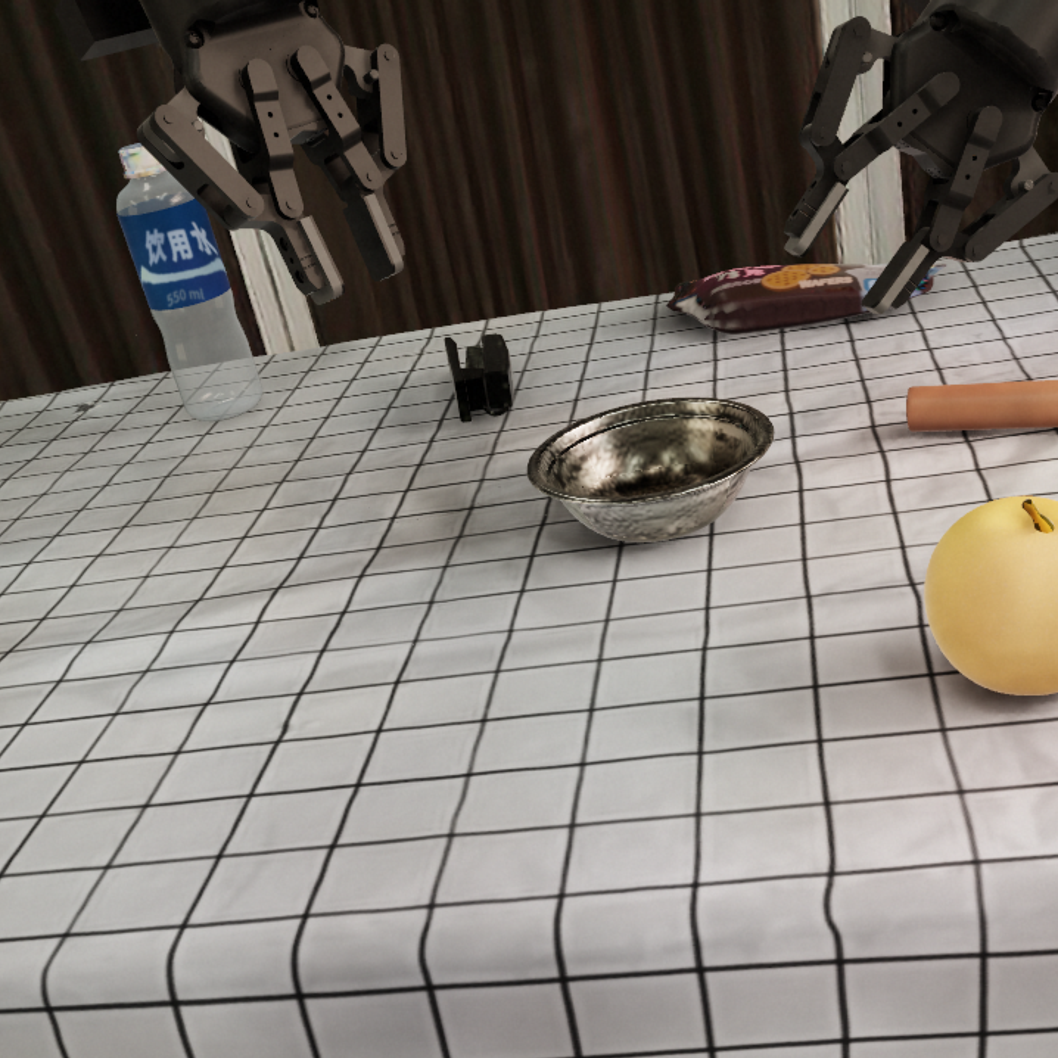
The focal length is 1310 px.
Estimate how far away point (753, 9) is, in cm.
104.4
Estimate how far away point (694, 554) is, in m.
0.675
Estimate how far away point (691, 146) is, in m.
1.098
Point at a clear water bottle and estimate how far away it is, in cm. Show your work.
Position in the image: (184, 302)
Edge pixels: (148, 175), (233, 416)
Apparent size = sqrt((233 - 148)^2 + (416 - 175)^2) = 256 px
Real size ≈ 18.1 cm
Distance from the camera = focal length * real size / apparent size = 1310 * 18.1 / 256 = 92.6 cm
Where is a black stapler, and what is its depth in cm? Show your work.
Position in the image: (492, 355)
Edge pixels: (452, 380), (510, 370)
Apparent size = sqrt((510 - 452)^2 + (380 - 370)^2) = 59 px
Real size ≈ 4.2 cm
Distance from the camera = focal length * real size / apparent size = 1310 * 4.2 / 59 = 93.3 cm
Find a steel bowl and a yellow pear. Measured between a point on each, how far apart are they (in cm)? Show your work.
Steel bowl: at (600, 470), depth ≈ 75.2 cm
Yellow pear: at (1029, 621), depth ≈ 48.3 cm
Difference in the image plane ≈ 17.3 cm
Depth difference = 75.2 - 48.3 = 26.9 cm
Straight-line distance = sqrt(difference in the image plane^2 + depth difference^2) = sqrt(17.3^2 + 26.9^2) = 32.0 cm
